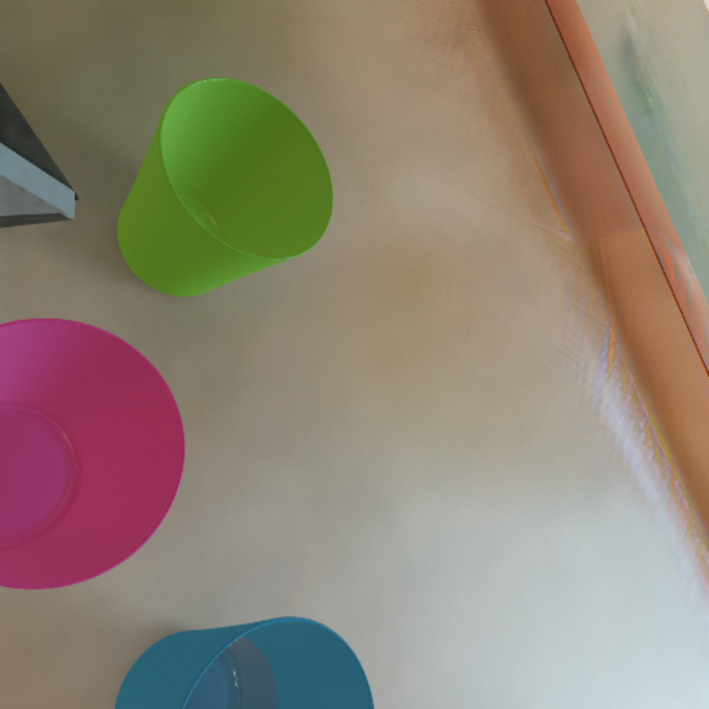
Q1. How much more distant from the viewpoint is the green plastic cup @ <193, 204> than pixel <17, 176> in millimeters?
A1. 211 millimeters

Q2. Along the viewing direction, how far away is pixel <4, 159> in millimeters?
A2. 118 millimeters

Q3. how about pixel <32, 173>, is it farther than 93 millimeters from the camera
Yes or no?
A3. Yes

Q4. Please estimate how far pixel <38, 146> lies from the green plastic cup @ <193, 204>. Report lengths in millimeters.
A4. 207 millimeters

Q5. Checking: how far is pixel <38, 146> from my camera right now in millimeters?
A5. 130 millimeters

